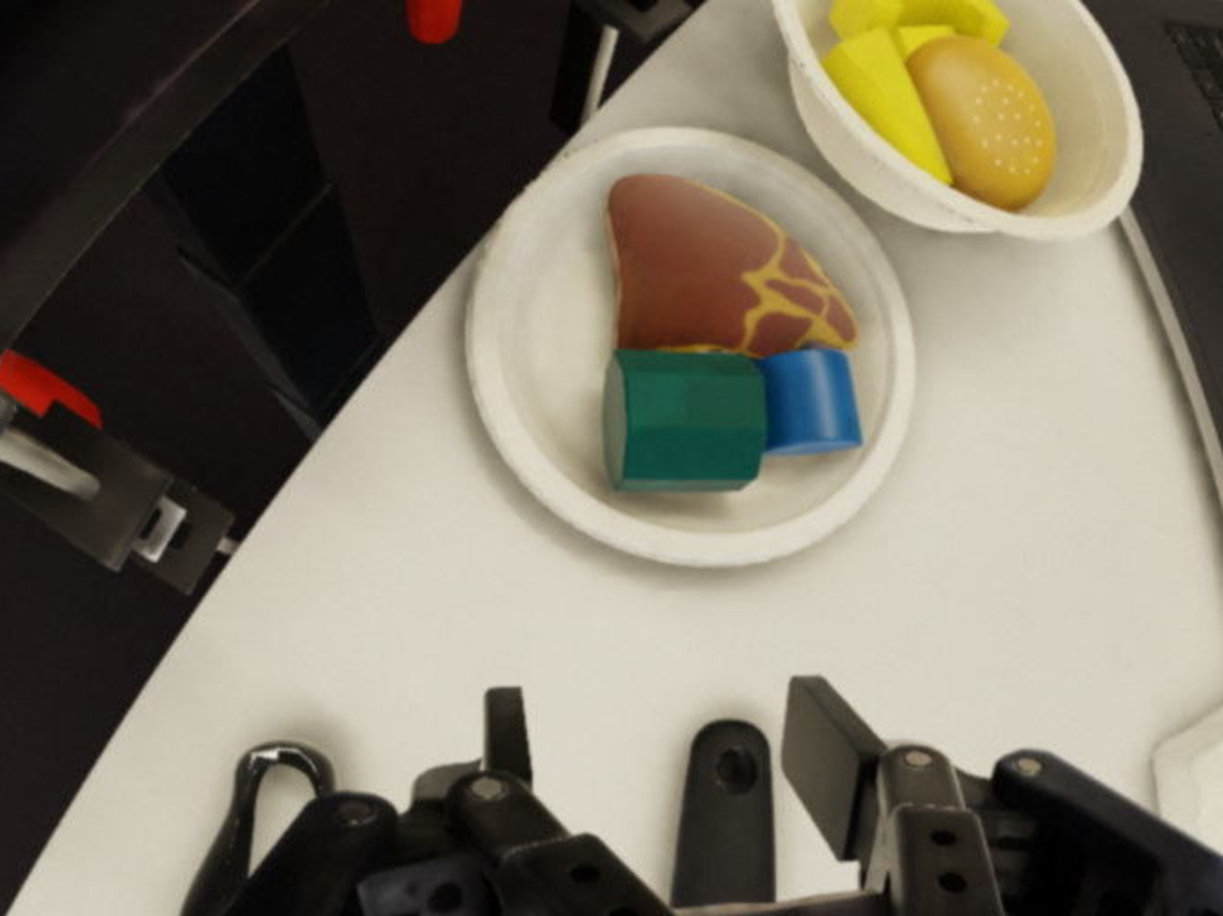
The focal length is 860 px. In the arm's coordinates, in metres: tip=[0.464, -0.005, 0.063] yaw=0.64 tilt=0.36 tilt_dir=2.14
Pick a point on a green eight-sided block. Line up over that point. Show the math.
Green eight-sided block: at (687, 433)
Where the gripper would land: (584, 686)
Gap right in the image ≈ 0.025 m
Gap up in the image ≈ 0.070 m
Image right, in the arm's axes = (cos(yaw), sin(yaw)) = (cos(0.64), sin(0.64)) = (0.802, 0.597)
Image up, in the arm's axes = (-sin(yaw), cos(yaw)) = (-0.597, 0.802)
Move = gap right × image right + gap up × image up = 0.025 × (0.802, 0.597) + 0.070 × (-0.597, 0.802) = (-0.022, 0.071) m
Target = tip + move = (0.464, -0.005) + (-0.022, 0.071) = (0.442, 0.066) m
Distance to move = √((-0.022)² + 0.071²) = 0.074 m
Lined up already (within 0.02 m)? 0.074 ≥ 0.02, so no
